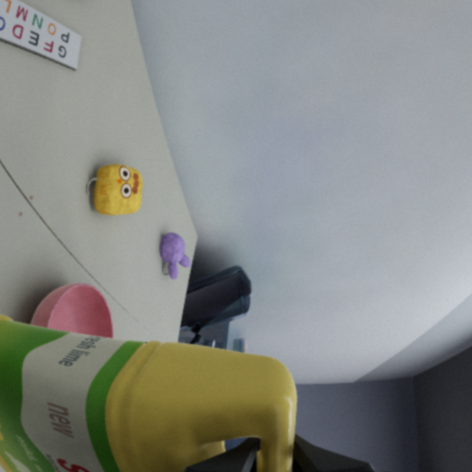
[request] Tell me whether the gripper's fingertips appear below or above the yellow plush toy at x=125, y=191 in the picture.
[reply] Below.
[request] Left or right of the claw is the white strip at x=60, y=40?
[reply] Left.
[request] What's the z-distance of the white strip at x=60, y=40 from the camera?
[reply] 23.3 centimetres.
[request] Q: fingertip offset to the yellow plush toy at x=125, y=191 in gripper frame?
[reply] Left 21.3 centimetres, then up 21.1 centimetres, then forward 23.6 centimetres.
